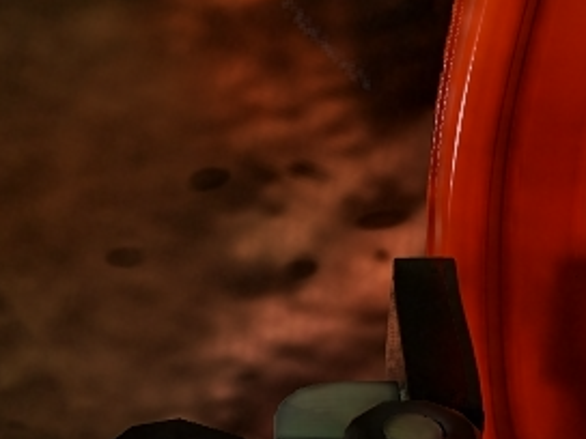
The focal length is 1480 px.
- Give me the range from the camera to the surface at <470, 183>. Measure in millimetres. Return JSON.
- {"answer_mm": 197}
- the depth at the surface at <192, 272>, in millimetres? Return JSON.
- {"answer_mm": 316}
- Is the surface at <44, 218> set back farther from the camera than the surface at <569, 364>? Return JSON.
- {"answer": true}
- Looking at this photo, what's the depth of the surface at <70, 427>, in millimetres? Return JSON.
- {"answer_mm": 330}
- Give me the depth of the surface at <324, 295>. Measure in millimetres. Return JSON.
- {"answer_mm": 315}
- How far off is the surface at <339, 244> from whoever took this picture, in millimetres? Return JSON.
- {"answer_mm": 311}
